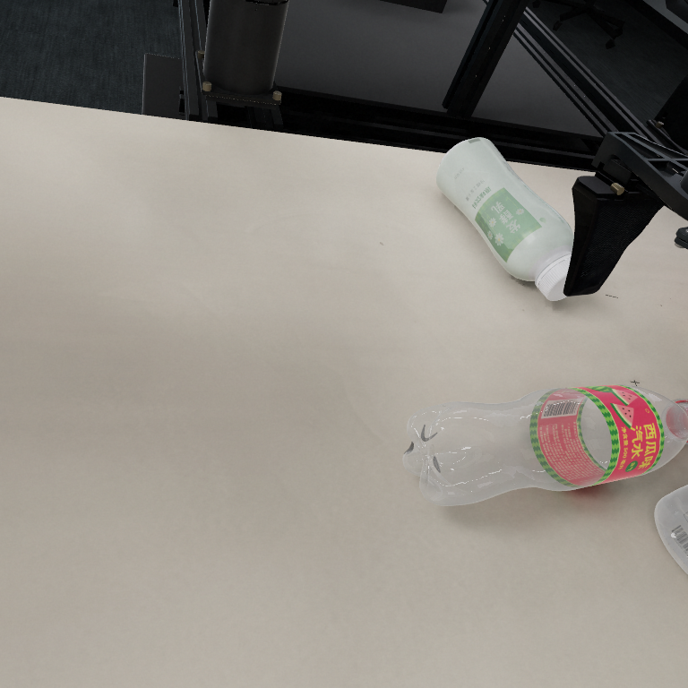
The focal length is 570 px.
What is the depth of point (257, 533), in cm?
30.8
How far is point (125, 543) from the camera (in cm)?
28.9
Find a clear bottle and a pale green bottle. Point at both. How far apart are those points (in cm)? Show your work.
Clear bottle: pixel (468, 441), depth: about 30.6 cm
Pale green bottle: pixel (499, 201), depth: about 49.7 cm
Difference across the image: about 19.8 cm
Depth difference = 49.7 - 30.6 = 19.1 cm
Distance = sqrt(difference across the image^2 + depth difference^2) = sqrt(19.8^2 + 19.1^2) = 27.5 cm
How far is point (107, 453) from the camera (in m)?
0.32
